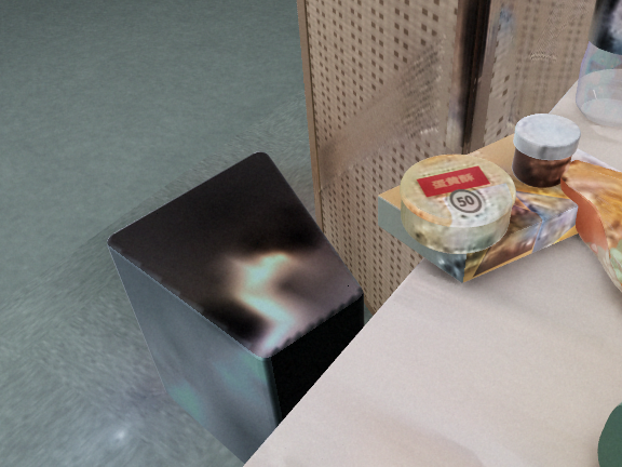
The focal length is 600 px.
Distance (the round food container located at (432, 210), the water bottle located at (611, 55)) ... 23.5 cm.
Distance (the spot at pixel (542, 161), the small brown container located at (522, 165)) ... 1.5 cm.
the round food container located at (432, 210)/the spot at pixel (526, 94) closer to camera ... The round food container located at (432, 210).
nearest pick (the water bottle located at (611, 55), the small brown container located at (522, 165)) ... The small brown container.
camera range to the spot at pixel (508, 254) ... 37.9 cm.
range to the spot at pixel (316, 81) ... 109.7 cm.
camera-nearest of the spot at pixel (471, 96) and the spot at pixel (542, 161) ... The spot at pixel (542, 161).
